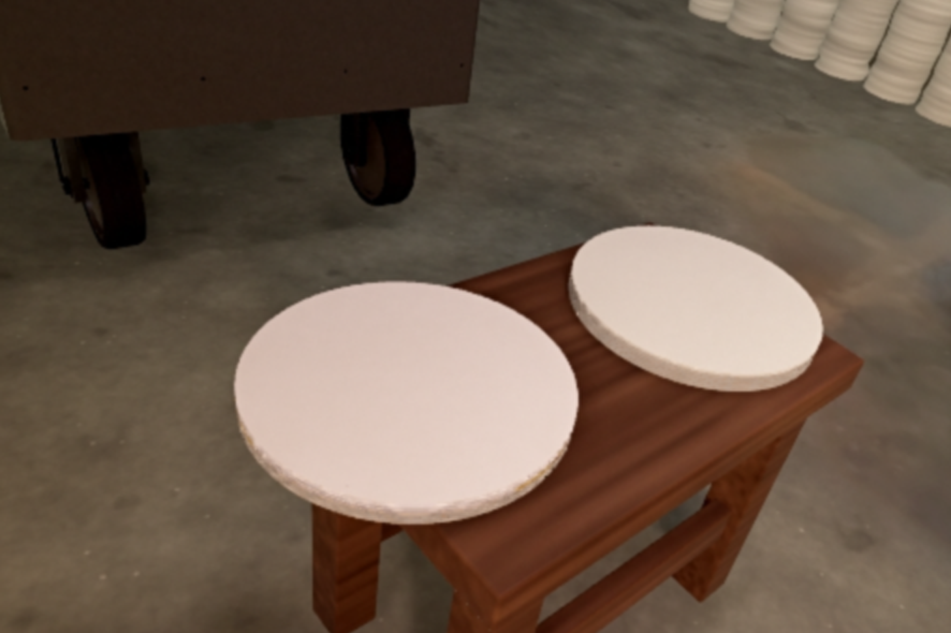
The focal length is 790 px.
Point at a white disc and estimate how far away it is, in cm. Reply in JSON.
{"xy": [480, 373], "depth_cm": 49.8}
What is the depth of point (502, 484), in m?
0.429
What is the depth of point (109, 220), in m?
0.932
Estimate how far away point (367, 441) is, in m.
0.435
